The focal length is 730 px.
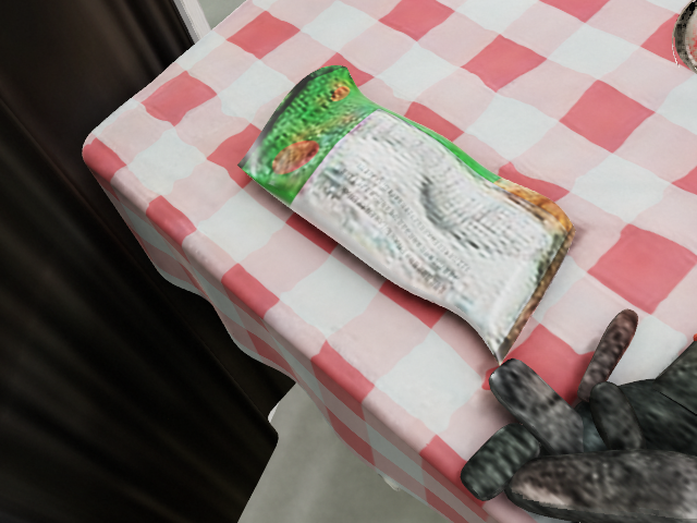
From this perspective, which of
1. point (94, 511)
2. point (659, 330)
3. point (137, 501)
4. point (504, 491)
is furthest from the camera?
point (137, 501)

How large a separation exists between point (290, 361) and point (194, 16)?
363 millimetres

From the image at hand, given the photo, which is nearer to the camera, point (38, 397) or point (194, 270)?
point (194, 270)

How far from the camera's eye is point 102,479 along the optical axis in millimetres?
653

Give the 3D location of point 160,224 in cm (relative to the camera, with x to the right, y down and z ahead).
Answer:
(-12.2, -2.4, 47.9)

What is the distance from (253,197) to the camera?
1.555 ft

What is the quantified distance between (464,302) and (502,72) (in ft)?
0.60

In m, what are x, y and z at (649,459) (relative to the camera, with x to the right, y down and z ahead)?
(0.129, 0.085, 0.314)

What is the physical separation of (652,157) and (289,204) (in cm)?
21.6

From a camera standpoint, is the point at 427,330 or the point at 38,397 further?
the point at 38,397

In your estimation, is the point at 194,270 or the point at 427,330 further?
the point at 194,270

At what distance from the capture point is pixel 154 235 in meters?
0.53

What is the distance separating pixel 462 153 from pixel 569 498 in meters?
0.20

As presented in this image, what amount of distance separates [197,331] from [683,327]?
529 mm

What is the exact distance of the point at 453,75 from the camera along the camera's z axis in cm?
49.1

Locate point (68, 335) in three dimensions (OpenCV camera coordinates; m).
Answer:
(-0.213, 0.056, 0.558)

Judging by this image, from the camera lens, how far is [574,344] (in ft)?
1.25

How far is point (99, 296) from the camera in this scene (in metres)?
0.58

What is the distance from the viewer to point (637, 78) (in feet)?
1.51

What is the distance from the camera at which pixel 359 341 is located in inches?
15.99

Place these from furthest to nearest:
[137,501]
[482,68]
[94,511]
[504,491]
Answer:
[137,501], [94,511], [482,68], [504,491]

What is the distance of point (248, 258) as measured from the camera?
1.474ft

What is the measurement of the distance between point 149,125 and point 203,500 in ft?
1.62
